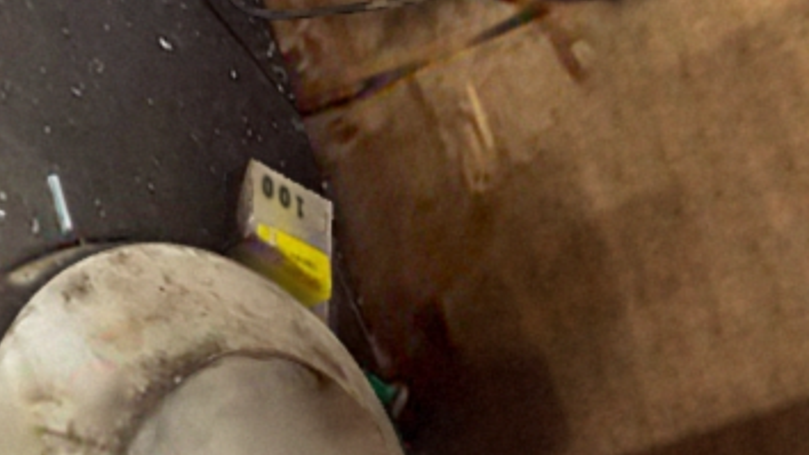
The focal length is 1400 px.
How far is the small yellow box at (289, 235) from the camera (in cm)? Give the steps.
Physical size ≈ 4.9 cm
Endpoints: (225, 194), (331, 262)
Size in pixels = √((331 − 225)² + (262 − 194)²) = 126 px
Distance from the camera = focal length × physical size ÷ size in pixels = 1400 × 4.9 ÷ 126 = 54.4 cm
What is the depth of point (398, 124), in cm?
55.9
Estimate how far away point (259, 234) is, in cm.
52.0
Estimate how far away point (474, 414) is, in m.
0.55
